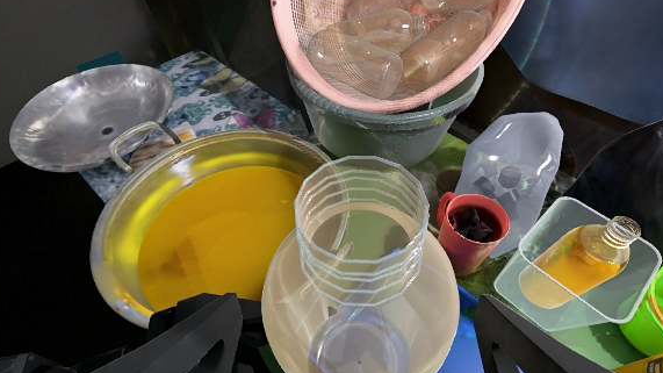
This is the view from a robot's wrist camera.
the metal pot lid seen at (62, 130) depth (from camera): 57 cm
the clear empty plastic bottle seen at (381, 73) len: 17 cm
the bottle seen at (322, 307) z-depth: 7 cm
